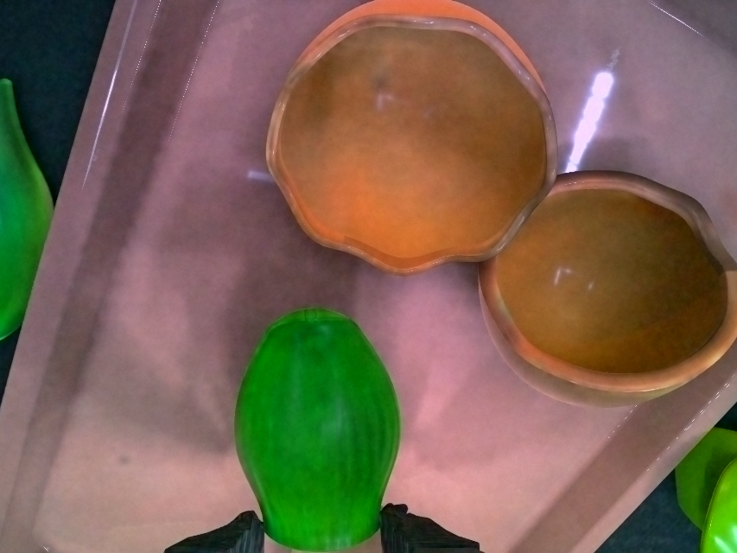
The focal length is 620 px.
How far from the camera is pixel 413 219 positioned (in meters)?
0.115

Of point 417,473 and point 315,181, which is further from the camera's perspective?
point 417,473

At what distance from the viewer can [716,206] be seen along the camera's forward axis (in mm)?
133

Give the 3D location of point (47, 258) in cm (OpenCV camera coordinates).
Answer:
(-6.0, -0.3, 11.5)

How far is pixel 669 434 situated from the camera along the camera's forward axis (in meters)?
0.152

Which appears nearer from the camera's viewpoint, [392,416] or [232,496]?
[392,416]

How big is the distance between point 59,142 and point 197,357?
0.178 feet

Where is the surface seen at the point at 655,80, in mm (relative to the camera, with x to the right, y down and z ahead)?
(54, -37, 120)

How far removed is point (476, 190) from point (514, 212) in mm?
13

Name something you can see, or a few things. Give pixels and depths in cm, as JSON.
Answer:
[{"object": "green toy vegetable", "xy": [292, 383], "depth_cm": 11.5}]

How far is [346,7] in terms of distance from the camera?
0.357 ft

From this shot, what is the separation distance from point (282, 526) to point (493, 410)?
0.191 ft

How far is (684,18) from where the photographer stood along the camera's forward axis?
114 millimetres

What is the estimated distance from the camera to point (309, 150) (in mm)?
109

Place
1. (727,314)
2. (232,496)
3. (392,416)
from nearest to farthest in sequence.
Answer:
(727,314), (392,416), (232,496)

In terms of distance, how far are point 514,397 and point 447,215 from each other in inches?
2.40

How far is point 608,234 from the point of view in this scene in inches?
5.07

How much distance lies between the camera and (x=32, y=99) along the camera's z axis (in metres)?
0.114
